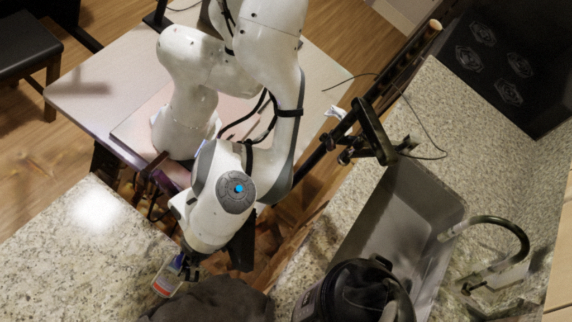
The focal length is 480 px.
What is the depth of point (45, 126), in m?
2.167
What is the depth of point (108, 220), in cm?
119.6
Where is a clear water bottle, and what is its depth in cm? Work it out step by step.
Position in the image: (163, 287)
Opposite edges: (160, 268), (182, 283)
Size in pixels = √((182 - 160)² + (283 - 268)²) = 27 px
Physical size ≈ 5.9 cm
Distance from the camera = focal length × physical size / size in pixels = 480 × 5.9 / 27 = 104.9 cm
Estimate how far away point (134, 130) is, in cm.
132.6
